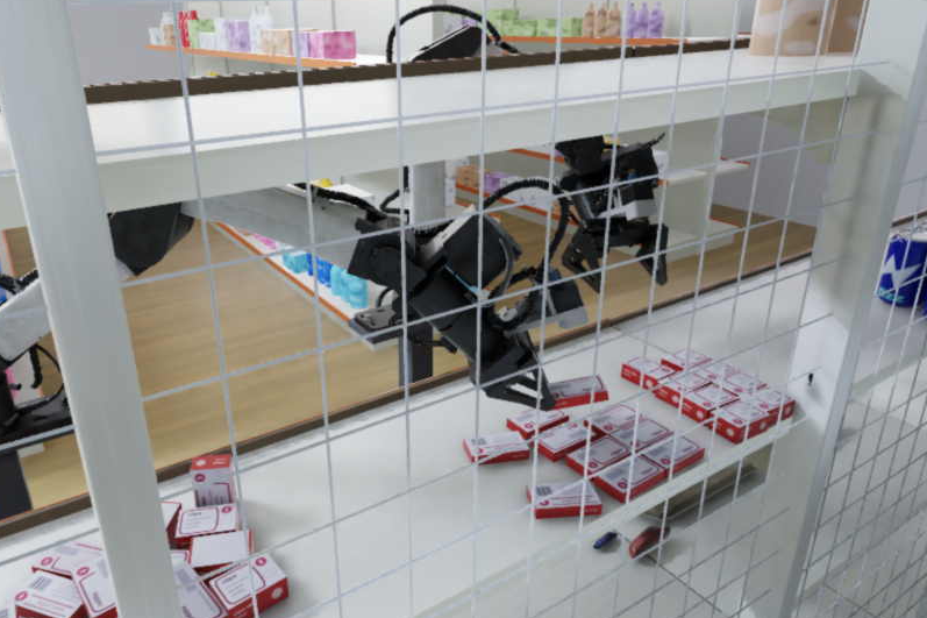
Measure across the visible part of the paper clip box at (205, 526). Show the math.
Physical size: about 5.7 cm
Edges: (177, 531), (239, 522)
Size in the image = sqrt((239 - 177)^2 + (531 - 522)^2) = 63 px
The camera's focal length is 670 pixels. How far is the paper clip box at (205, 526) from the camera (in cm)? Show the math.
Distance = focal length * physical size / size in the image = 670 * 5.7 / 63 = 60.6 cm
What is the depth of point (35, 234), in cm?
28.8
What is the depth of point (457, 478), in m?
0.716
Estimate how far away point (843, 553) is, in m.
1.075
